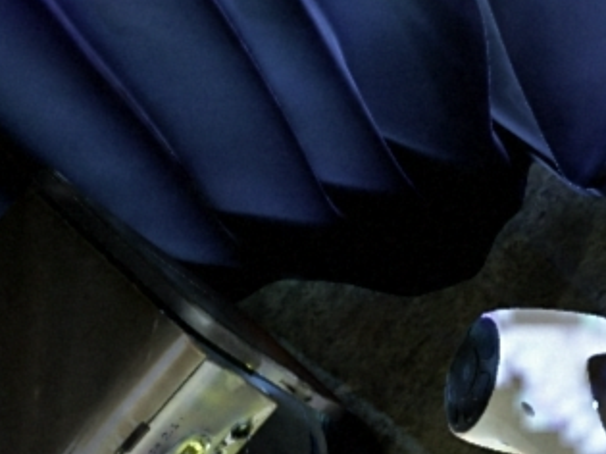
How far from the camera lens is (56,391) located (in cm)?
138.8

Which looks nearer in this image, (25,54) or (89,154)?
(25,54)

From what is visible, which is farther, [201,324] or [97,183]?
[97,183]

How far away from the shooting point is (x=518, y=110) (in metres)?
1.645

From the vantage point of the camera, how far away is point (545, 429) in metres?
1.064

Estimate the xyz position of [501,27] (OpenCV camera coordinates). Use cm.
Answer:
(15.4, -15.6, 153.0)

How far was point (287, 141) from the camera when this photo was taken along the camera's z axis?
1.604m

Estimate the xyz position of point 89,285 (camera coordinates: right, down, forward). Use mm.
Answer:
(-148, 41, 1404)

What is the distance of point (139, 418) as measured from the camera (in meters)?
1.372

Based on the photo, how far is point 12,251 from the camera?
143.2 cm

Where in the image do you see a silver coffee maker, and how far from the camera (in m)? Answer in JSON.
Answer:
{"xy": [31, 337], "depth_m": 1.406}

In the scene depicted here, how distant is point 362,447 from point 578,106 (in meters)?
0.336

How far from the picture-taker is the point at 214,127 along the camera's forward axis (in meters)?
1.612

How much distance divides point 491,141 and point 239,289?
0.883 feet

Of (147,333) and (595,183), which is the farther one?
(595,183)

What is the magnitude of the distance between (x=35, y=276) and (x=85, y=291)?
41 millimetres

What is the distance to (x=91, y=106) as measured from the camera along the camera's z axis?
58.96 inches

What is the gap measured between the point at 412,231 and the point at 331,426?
0.185 meters
